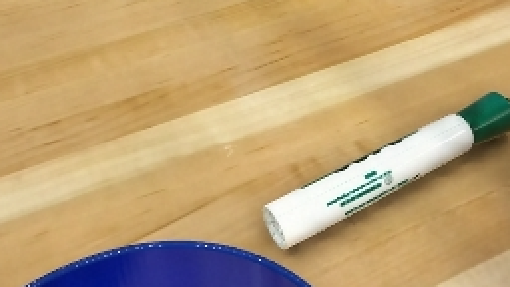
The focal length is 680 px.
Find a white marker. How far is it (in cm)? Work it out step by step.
Pixel: (333, 194)
Opposite edges: (269, 231), (470, 126)
Apparent size = sqrt((470 - 269)**2 + (231 - 126)**2) = 227 px
True size ~ 9.1 cm
Distance from the camera = focal length * true size / apparent size = 680 * 9.1 / 227 = 27.3 cm
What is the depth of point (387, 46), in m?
0.353
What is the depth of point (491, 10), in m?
0.378
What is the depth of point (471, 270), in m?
0.244
